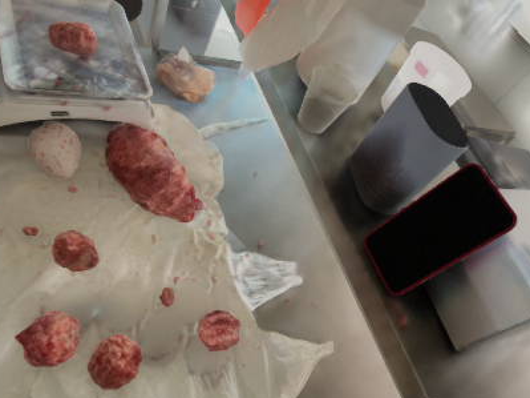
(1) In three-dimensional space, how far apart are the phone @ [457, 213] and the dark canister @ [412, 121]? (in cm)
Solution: 11.5 cm
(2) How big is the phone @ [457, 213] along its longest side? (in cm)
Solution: 15.6 cm
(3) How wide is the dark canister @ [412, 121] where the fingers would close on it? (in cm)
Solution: 10.2 cm
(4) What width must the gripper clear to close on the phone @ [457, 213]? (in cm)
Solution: 8.0 cm
